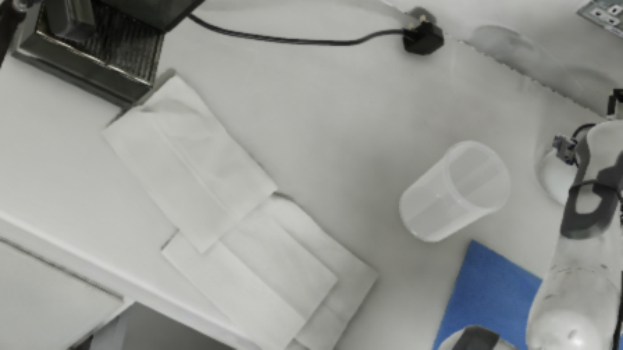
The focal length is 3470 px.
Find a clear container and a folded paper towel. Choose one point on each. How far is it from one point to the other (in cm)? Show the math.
Clear container: pixel (479, 168), depth: about 449.6 cm
Folded paper towel: pixel (249, 282), depth: about 434.9 cm
Offset in the image plane: about 33.4 cm
Depth offset = 449.6 - 434.9 = 14.7 cm
Distance = sqrt(offset in the image plane^2 + depth offset^2) = sqrt(33.4^2 + 14.7^2) = 36.5 cm
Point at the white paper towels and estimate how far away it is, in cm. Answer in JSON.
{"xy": [326, 322], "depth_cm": 438.3}
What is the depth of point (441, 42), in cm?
463.1
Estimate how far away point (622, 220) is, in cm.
427.5
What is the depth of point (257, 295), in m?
4.347
